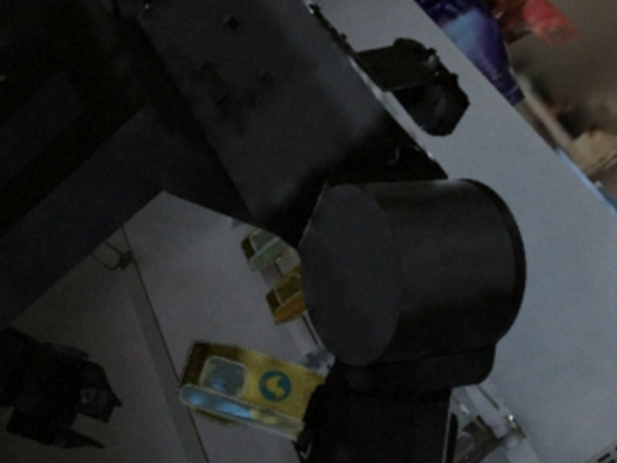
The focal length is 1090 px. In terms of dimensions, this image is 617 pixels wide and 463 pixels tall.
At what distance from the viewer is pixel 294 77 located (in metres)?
0.790

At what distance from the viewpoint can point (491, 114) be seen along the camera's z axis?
1.695 meters

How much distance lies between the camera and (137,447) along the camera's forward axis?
1760 millimetres

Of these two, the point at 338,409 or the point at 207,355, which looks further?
the point at 207,355

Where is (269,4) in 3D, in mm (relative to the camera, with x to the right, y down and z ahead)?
(-30, -173, 835)

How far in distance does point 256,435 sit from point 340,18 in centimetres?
82.2

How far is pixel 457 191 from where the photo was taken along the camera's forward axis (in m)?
0.734

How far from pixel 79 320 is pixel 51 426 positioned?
97.6cm

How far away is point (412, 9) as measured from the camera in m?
1.932

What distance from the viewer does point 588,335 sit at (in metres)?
1.402

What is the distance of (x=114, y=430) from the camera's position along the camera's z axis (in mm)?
1813

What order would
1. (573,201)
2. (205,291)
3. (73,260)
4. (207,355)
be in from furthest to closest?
(205,291), (573,201), (207,355), (73,260)

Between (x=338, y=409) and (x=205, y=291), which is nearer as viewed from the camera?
(x=338, y=409)

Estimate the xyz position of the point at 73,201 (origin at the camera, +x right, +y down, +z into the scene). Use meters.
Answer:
(-0.166, -0.022, 0.756)

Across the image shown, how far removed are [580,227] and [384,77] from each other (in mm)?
686

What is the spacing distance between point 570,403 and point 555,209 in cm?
29.3

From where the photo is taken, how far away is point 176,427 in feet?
5.562
